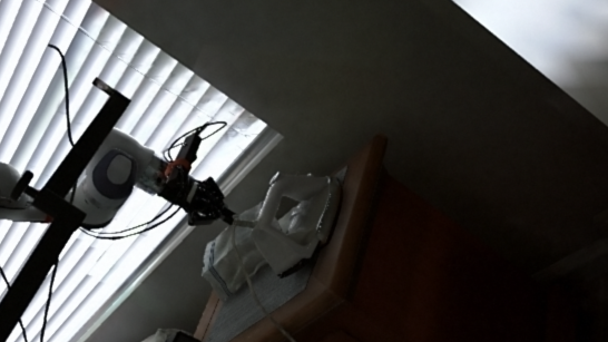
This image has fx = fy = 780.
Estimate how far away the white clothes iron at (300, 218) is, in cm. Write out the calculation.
True span ≈ 15.3 cm
Opposite edges: (270, 187), (325, 245)
Span in the image = √((325 − 270)² + (245 − 187)²) = 80 px
Depth = focal length × true span ÷ span in the image = 780 × 15.3 ÷ 80 = 149.2 cm
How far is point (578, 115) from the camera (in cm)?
147.2
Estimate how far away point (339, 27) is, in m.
1.484
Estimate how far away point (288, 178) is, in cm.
148.3
